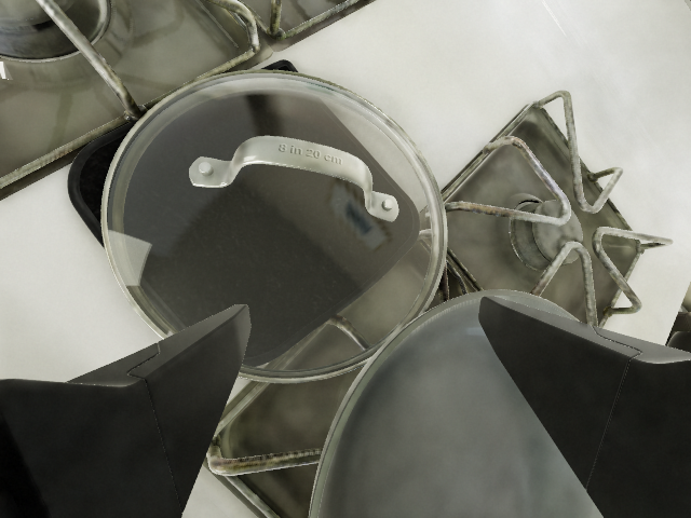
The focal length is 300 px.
Question: How far from the camera would you say the point at (618,194) is?
Answer: I'd say 35.2 centimeters.

Question: Please report the distance between the lens and the point at (476,22).
Answer: Its depth is about 31.5 centimeters.

Question: camera to the stove grate @ (481,209) distance pls
Answer: Roughly 22.8 centimeters.

Question: Tell which is farther away: the point at (463,381) or the point at (544,241).
Answer: The point at (544,241) is farther.

Question: What distance separates the point at (468,409) from the camera?
Answer: It's roughly 19.2 centimeters from the lens.

Question: From where this photo was taken, how far away is the point at (447,302)?
Answer: Roughly 14.5 centimeters from the viewpoint.

Question: Quick check: how far is the point at (447,302) from the stove grate @ (481,209)?
Answer: Just about 11.6 centimeters.

Question: Say the depth of the point at (605,384).
Answer: It's roughly 6.5 centimeters from the lens.

